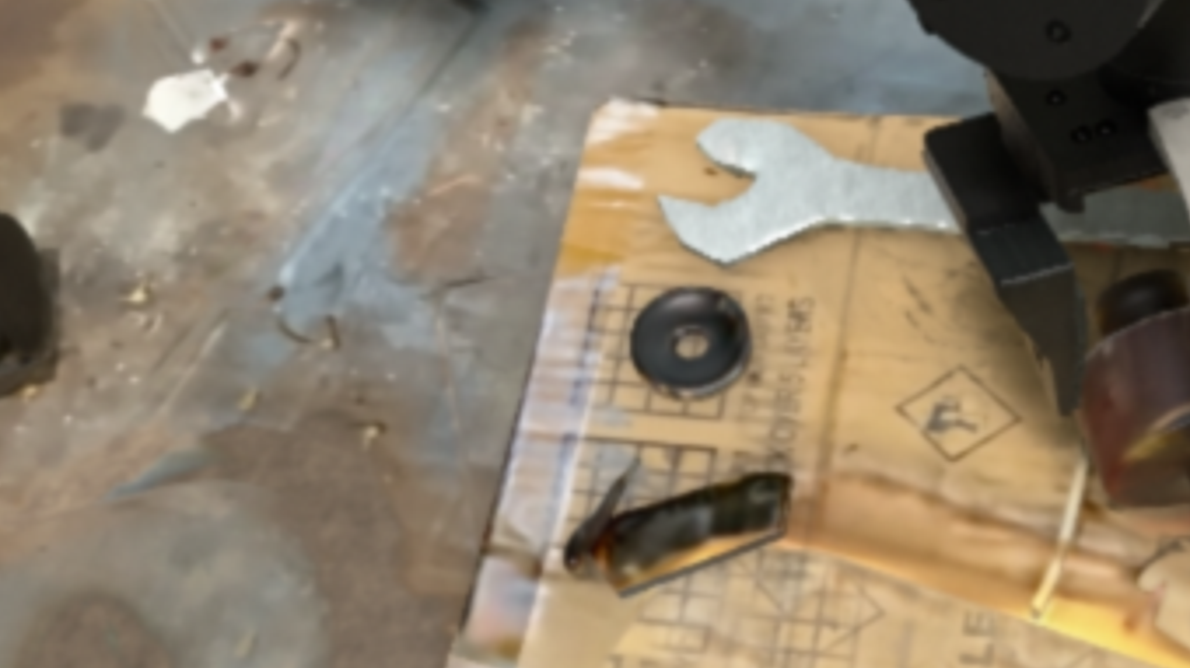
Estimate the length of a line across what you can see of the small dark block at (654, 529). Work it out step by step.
Actual size ≈ 6.5 cm
Edge pixels: (581, 523), (780, 542)
Size in the image = √((780 − 581)² + (542 − 523)²) = 200 px
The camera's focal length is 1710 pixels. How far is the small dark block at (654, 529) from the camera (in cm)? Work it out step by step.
Depth = focal length × actual size ÷ size in the image = 1710 × 6.5 ÷ 200 = 55.6 cm
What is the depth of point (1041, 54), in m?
0.339
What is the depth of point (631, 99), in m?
0.658
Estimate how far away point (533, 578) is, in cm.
55.6
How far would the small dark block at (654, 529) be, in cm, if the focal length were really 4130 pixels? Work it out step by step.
Depth = focal length × actual size ÷ size in the image = 4130 × 6.5 ÷ 200 = 134.2 cm
